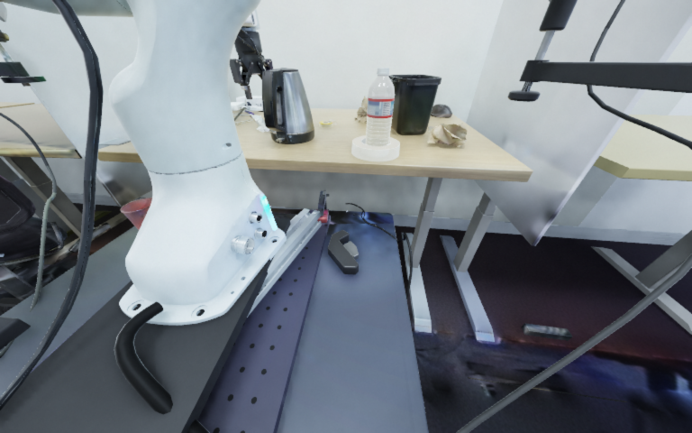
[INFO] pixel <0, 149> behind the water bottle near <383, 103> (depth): 14.1 cm
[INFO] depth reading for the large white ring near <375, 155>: 53.3 cm
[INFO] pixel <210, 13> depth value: 18.7 cm
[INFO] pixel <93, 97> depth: 18.0 cm
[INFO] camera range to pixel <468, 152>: 59.9 cm
